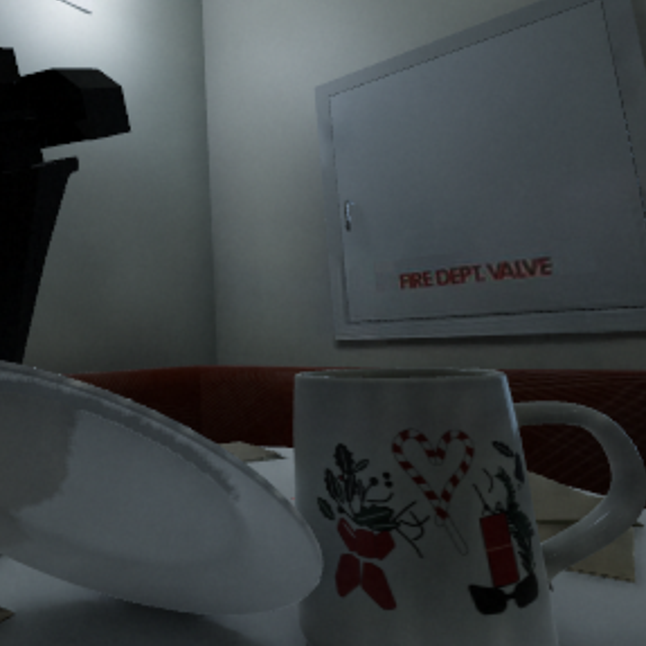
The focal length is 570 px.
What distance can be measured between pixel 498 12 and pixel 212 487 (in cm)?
149.9

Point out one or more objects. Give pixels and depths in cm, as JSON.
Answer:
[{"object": "large white plate", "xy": [145, 498], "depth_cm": 21.8}, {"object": "white mug", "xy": [395, 606], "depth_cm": 23.2}]

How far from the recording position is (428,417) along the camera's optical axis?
0.236m

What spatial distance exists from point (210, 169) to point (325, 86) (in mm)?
482

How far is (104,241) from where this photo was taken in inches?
57.52

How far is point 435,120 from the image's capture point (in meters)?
1.464

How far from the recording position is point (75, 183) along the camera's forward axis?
1.378m

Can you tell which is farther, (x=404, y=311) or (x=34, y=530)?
(x=404, y=311)

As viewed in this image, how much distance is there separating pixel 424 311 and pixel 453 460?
1274 millimetres

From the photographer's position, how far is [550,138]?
1347mm

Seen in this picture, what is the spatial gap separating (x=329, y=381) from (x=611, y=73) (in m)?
1.302

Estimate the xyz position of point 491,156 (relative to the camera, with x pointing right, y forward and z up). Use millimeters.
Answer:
(360, 1405, 398)

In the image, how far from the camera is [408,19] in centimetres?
150.0

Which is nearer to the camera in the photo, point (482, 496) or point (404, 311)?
point (482, 496)

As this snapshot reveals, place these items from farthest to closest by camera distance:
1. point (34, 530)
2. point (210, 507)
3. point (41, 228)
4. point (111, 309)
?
point (111, 309), point (34, 530), point (210, 507), point (41, 228)

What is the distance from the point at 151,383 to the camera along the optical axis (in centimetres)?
137.7

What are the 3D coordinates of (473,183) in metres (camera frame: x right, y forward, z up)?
(0.324, 1.427, 0.341)

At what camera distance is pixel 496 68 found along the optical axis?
139.1 centimetres
